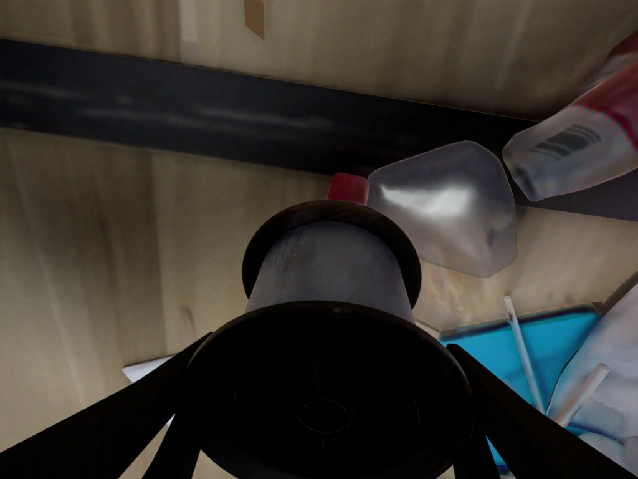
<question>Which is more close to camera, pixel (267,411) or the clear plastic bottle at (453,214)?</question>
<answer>Pixel (267,411).</answer>
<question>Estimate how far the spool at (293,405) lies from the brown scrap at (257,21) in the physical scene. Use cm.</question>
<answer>Approx. 17.5 cm.</answer>
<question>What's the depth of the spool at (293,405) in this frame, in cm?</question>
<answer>Approx. 9.5 cm.</answer>
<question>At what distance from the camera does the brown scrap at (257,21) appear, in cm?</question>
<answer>Approx. 17.9 cm.</answer>
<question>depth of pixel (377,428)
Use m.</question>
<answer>Approx. 0.102 m.</answer>
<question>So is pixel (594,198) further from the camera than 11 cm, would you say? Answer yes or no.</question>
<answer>Yes.</answer>
